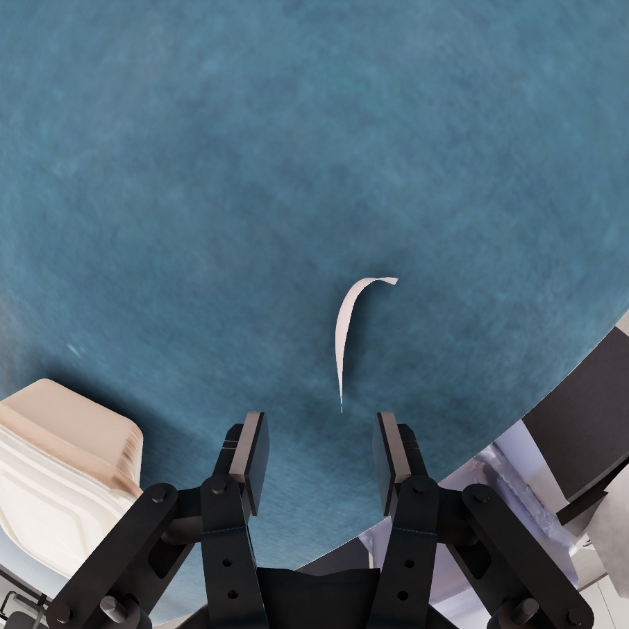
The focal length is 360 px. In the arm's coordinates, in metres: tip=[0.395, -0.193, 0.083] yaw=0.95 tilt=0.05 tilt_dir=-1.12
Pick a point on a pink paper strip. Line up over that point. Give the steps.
Pink paper strip: pixel (357, 286)
Spot straight below the gripper: (323, 380)
Gap right in the image ≈ 0.014 m
Gap up in the image ≈ 0.052 m
Image right, in the arm's axes = (cos(yaw), sin(yaw)) = (cos(0.95), sin(0.95)) = (0.582, 0.813)
Image up, in the arm's axes = (-sin(yaw), cos(yaw)) = (-0.813, 0.582)
Move = gap right × image right + gap up × image up = 0.014 × (0.582, 0.813) + 0.052 × (-0.813, 0.582) = (-0.034, 0.042) m
New position = tip + move = (0.395, -0.193) + (-0.034, 0.042) = (0.361, -0.151) m
Length of the move = √((-0.034)² + 0.042²) = 0.054 m
Lined up already (within 0.02 m)? 0.054 ≥ 0.02, so no
